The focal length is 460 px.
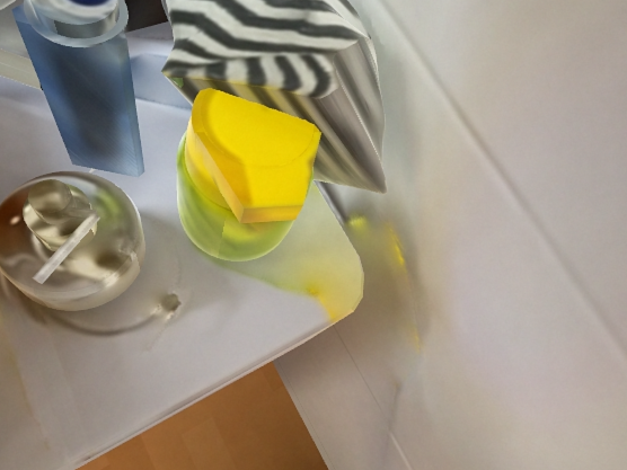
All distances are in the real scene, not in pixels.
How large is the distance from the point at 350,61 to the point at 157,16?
199 mm

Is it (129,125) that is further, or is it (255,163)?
(129,125)

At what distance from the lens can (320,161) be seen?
256 millimetres

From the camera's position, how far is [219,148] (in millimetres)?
204

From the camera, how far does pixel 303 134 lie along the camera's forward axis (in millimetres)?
218

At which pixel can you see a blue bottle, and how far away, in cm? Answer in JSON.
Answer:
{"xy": [95, 129], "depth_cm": 25.9}

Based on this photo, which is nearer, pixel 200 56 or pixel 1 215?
pixel 200 56

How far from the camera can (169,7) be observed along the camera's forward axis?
0.23 m

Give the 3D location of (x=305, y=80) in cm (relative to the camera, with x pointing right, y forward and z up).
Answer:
(-0.4, 20.7, 6.9)

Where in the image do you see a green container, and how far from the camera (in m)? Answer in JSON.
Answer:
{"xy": [217, 235], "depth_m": 0.255}

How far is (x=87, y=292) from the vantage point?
238 millimetres

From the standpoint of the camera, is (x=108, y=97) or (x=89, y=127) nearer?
(x=108, y=97)

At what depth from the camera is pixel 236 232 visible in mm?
247

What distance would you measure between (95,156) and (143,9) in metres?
0.12

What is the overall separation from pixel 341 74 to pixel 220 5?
70 millimetres

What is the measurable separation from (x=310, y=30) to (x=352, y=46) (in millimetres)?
21

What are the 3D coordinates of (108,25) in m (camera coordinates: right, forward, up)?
(-0.088, 0.201, 0.090)

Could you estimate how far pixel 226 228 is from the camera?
0.799 feet

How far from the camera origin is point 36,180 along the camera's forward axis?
0.816ft
